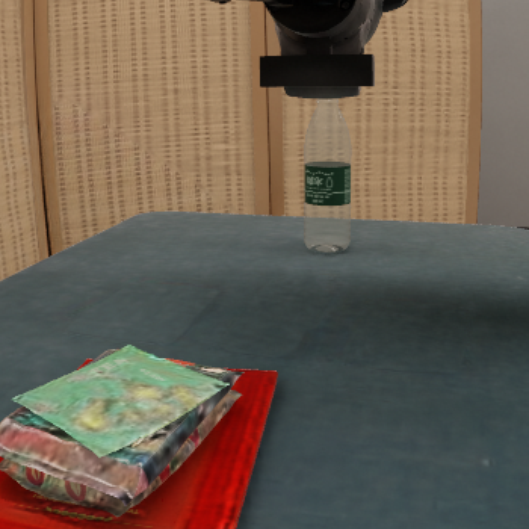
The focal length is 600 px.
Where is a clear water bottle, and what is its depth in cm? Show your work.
Pixel: (319, 224)
Edges: (303, 176), (350, 176)
Size in the image = 350 - 303 = 47 px
Real size ~ 6.2 cm
Depth = focal length * real size / size in the image = 600 * 6.2 / 47 = 79.1 cm
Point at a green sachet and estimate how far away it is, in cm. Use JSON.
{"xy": [130, 380], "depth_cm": 34.6}
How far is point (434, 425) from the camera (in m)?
0.38
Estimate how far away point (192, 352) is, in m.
0.50
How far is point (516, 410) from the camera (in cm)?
38.4
